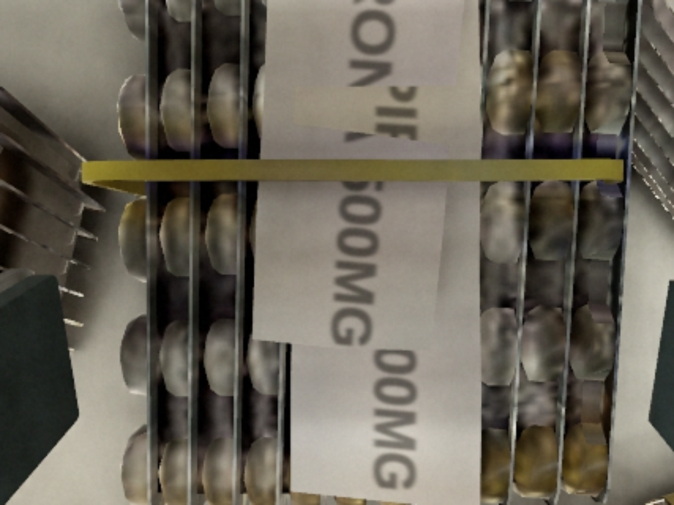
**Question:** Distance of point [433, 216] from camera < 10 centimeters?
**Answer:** yes

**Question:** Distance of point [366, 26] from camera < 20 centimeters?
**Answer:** yes

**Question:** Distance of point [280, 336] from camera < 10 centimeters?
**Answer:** yes

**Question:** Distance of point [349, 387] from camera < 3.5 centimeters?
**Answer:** no

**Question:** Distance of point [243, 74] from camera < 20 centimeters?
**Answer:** yes

